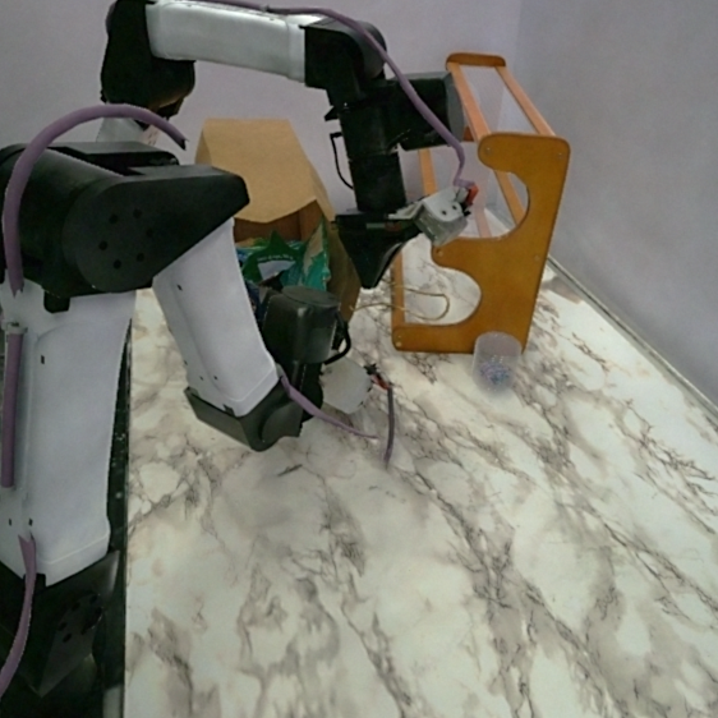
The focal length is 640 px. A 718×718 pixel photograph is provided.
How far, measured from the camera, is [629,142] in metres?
0.940

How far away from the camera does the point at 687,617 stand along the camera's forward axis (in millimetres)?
575

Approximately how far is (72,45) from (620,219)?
91.4 cm

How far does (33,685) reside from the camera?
1.439 ft

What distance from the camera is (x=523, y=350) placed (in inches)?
35.15

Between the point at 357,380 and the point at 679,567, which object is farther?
the point at 357,380

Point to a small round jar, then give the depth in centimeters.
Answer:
[483,372], 82.3 centimeters

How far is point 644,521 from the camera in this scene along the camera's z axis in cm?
66.4

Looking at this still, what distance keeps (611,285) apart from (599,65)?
0.346 meters

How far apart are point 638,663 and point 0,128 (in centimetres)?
118.1

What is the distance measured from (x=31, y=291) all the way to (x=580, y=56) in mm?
968

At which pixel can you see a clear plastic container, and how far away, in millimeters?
(488, 340), 829 millimeters

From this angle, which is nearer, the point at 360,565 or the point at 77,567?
the point at 77,567

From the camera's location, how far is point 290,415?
0.583m

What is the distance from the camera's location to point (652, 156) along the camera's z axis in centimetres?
89.7

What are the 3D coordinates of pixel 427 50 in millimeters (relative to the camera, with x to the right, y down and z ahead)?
(128, -573, 1174)

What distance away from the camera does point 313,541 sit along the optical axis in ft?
2.090

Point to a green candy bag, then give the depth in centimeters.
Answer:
[270,258], 88.5 centimeters

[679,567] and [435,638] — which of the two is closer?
[435,638]

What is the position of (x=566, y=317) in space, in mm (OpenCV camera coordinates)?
(328, -66, 992)
